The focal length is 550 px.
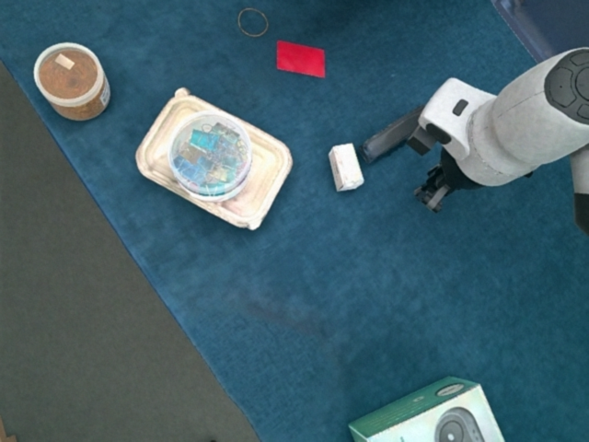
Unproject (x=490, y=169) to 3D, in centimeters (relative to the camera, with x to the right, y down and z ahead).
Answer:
(20.6, -5.4, 57.9)

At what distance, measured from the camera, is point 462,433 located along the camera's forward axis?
67.2cm

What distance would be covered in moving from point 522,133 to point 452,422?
0.366 metres

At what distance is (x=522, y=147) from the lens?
20.33 inches

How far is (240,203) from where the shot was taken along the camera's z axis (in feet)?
2.339

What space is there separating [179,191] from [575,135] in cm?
45.5

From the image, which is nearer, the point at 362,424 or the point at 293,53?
the point at 362,424

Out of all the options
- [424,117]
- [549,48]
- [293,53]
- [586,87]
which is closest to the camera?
[586,87]

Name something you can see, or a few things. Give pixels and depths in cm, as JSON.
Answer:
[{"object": "red rectangle", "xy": [307, 58], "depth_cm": 83.4}, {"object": "brown jar", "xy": [94, 110], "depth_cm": 74.9}, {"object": "dark grey stapler", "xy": [380, 139], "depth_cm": 79.1}, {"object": "small white box", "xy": [350, 176], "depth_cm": 77.3}]

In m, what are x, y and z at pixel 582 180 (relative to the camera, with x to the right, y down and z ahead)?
(0.280, -0.040, 0.537)

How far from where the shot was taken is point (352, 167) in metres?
0.777

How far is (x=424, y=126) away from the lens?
61.5 cm

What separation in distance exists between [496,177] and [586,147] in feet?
0.299

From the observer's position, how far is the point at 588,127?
1.512 ft

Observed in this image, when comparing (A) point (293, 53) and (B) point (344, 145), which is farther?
(A) point (293, 53)

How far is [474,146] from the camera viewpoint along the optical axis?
577 mm

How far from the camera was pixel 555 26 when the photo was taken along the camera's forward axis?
3.366 feet

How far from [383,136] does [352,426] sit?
40.0cm
